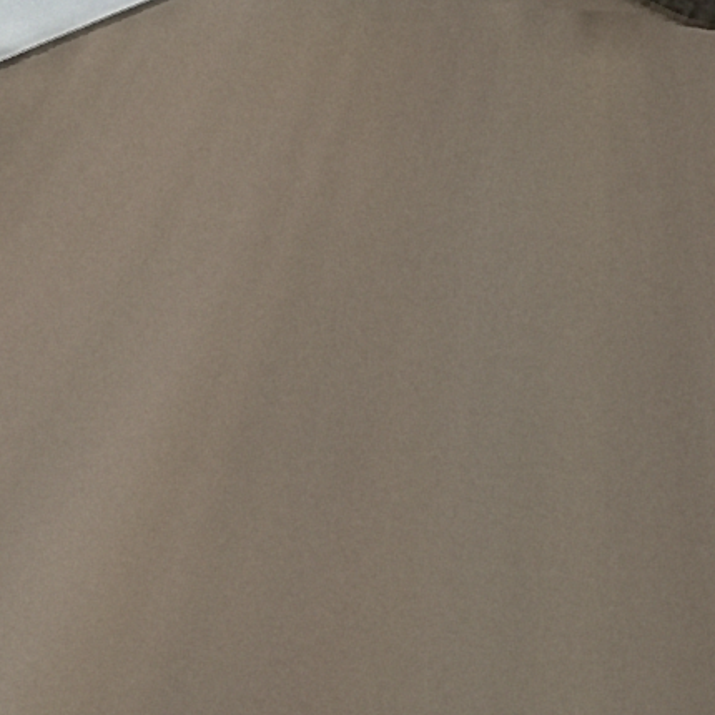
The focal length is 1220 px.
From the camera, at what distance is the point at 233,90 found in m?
0.26

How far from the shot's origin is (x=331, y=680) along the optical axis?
0.16 m

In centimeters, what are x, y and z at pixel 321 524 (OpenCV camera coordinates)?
(-0.5, 2.3, 17.5)

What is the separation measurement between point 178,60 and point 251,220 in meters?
0.06

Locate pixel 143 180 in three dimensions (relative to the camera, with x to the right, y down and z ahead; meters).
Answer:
(-0.042, -0.035, 0.237)

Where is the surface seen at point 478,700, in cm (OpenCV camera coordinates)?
(1.4, 4.1, 15.5)

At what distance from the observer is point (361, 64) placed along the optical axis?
0.877ft

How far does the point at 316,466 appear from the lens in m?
0.18

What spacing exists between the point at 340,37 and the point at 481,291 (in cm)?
9.4

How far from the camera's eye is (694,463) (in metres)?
0.18

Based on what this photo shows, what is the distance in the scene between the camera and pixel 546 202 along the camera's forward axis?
0.751 feet

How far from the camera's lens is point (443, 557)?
0.560 ft

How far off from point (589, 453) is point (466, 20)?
0.13 meters

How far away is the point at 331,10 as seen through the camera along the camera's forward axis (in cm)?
28.6

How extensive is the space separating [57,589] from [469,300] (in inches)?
3.30

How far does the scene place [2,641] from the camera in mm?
161
